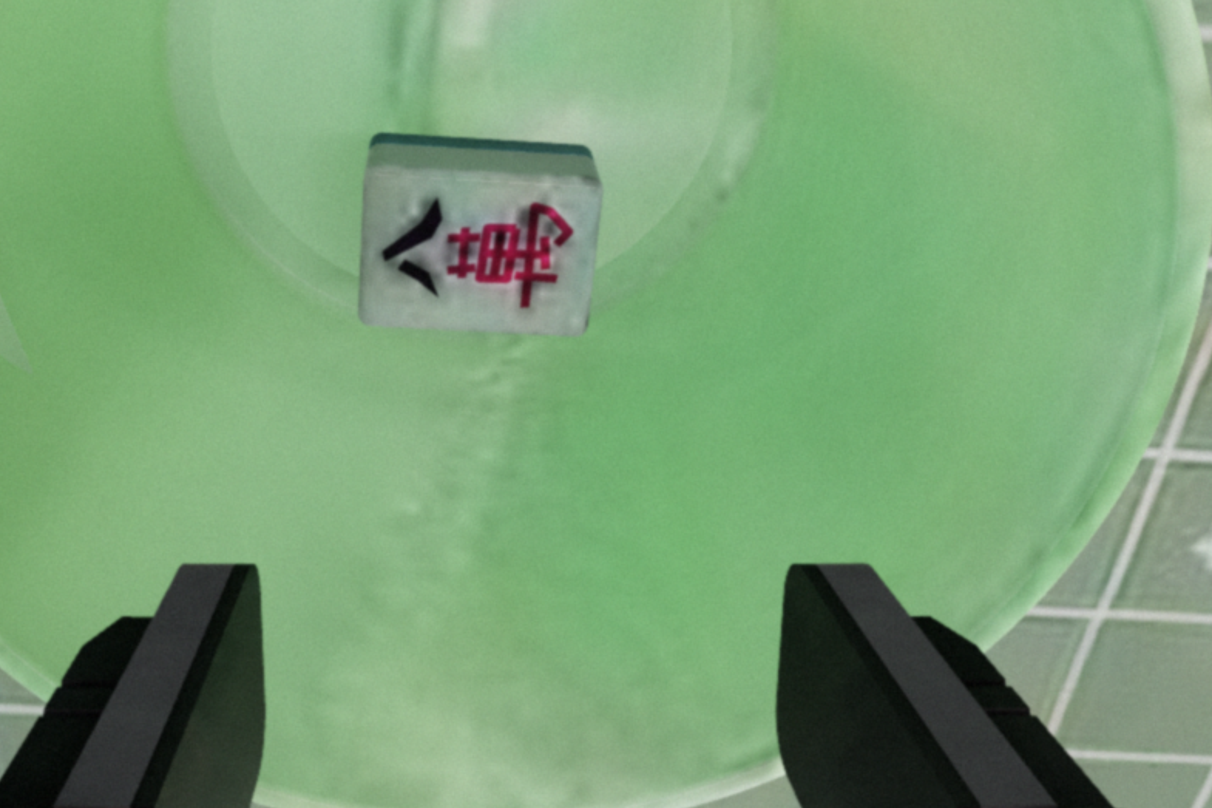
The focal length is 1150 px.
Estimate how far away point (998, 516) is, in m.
0.142
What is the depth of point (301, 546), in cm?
18.5
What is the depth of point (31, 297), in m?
0.164
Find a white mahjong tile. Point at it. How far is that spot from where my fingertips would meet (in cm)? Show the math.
Where the fingertips would meet: at (523, 669), depth ≈ 11.0 cm
White mahjong tile: at (467, 213), depth ≈ 20.9 cm
Ahead = object depth − fingertip depth = 20.9 − 11.0 = 9.9 cm
Right of the fingertips ≈ -0.4 cm
Down from the fingertips ≈ -4.9 cm
Total distance = √(ahead² + right² + down²) = √(9.9² + (-0.4)² + (-4.9)²) = 11.1 cm
